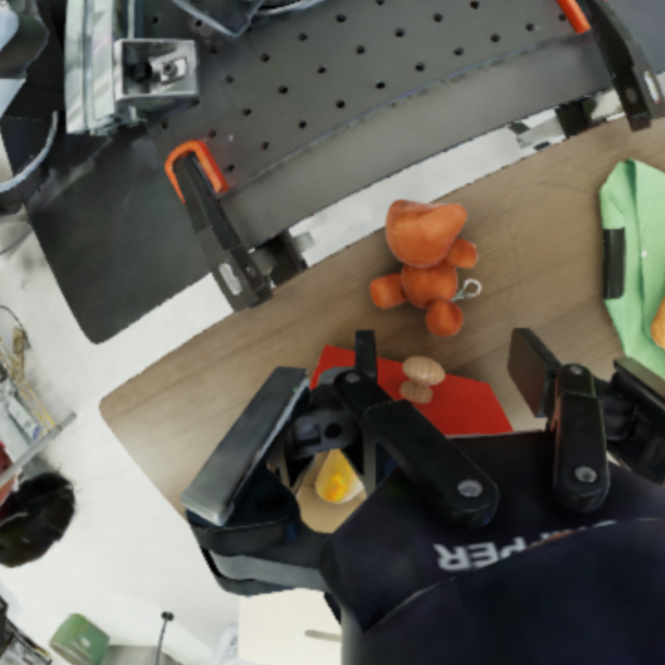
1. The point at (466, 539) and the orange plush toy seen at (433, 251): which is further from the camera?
the orange plush toy seen at (433, 251)
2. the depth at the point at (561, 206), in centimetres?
22.9 centimetres
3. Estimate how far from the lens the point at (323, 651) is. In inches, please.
9.4 inches
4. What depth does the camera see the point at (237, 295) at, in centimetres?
22.0 centimetres
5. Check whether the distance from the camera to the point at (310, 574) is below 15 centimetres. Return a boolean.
true
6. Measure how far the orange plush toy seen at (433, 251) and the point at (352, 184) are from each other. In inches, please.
2.6 inches
